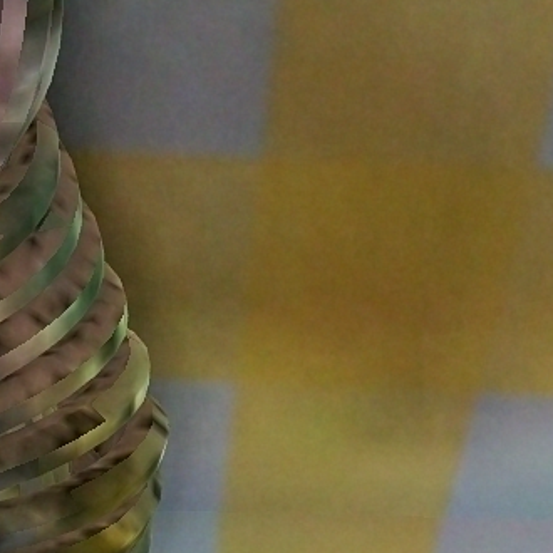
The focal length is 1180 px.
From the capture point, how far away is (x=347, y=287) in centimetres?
12.5

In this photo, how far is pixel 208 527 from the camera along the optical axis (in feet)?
0.46

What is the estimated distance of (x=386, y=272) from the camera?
12.5cm

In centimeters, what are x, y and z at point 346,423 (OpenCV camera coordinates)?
(0.8, 1.7, 13.5)

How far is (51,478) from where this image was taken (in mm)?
104

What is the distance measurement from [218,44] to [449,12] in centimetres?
2.1

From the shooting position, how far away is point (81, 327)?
0.10m

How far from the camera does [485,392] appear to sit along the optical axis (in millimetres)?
134

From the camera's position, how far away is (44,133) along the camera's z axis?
0.319 ft

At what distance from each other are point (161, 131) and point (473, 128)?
30 millimetres

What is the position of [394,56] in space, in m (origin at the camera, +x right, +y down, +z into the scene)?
(0.011, -0.021, 0.113)

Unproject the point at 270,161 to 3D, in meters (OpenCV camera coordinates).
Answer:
(-0.001, -0.011, 0.117)

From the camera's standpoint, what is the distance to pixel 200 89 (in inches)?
4.44

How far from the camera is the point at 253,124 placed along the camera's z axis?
0.12 meters
